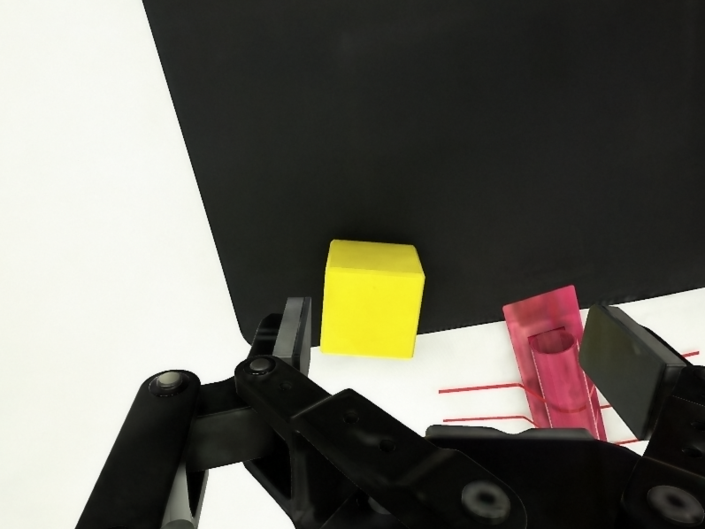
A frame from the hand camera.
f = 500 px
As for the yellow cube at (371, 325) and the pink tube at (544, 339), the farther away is the pink tube.
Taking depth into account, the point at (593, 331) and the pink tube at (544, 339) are 17 cm apart.
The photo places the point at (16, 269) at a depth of 30 cm.
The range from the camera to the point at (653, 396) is 12 cm.
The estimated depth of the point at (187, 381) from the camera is 10 cm.
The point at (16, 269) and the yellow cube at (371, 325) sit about 22 cm from each other.
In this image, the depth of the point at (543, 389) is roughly 31 cm.
